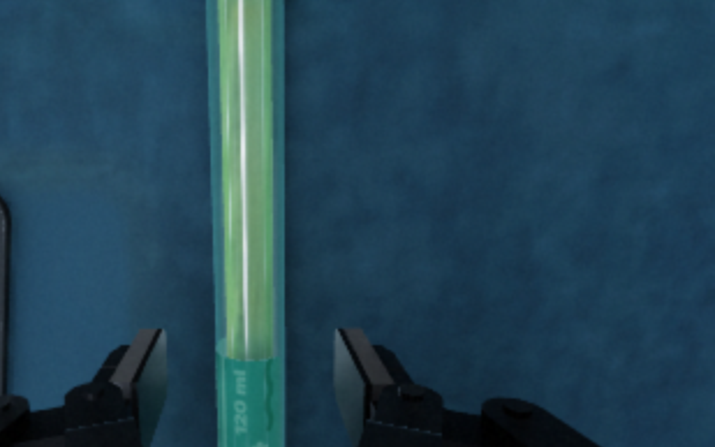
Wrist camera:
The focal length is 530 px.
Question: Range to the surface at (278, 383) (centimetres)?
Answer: approx. 19.1 cm

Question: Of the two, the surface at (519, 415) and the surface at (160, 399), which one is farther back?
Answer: the surface at (160, 399)

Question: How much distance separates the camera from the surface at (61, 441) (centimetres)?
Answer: approx. 9.3 cm

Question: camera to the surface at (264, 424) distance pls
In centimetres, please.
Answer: approx. 18.8 cm

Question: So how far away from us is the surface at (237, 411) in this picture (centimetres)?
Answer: approx. 18.5 cm

